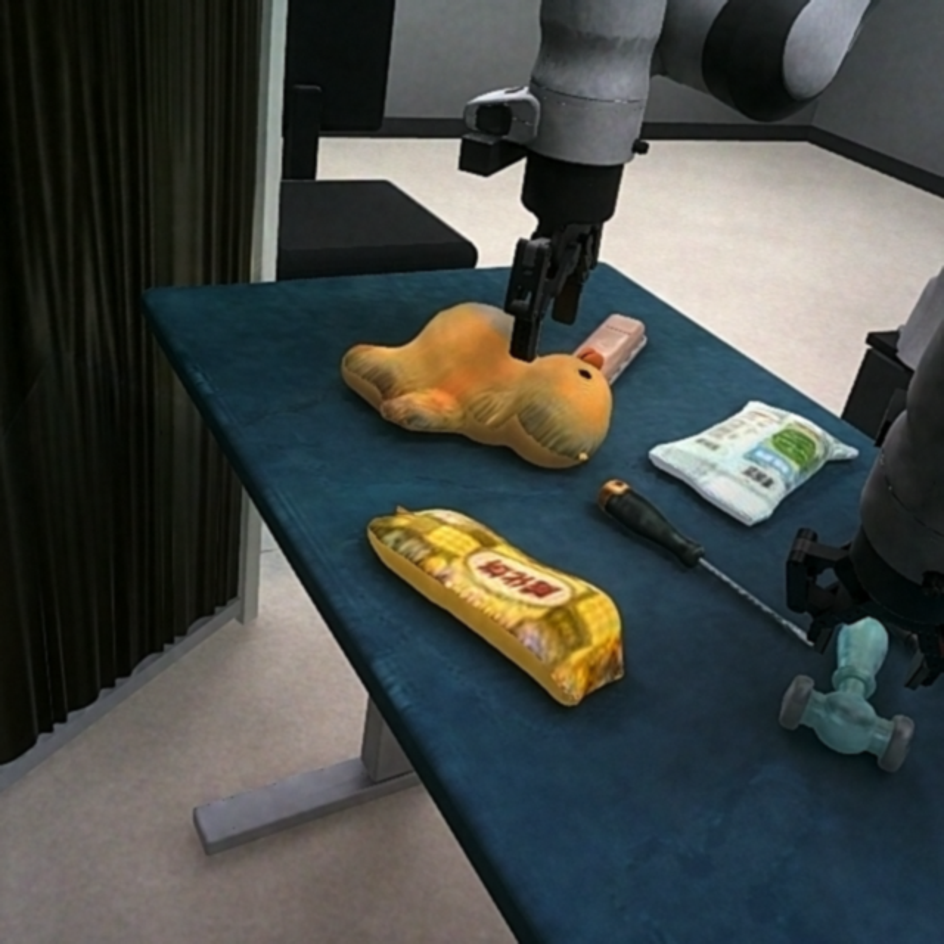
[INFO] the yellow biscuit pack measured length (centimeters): 18.9
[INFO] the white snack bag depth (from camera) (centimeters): 87.8
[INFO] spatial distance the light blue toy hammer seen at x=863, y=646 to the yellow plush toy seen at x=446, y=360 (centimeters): 39.9
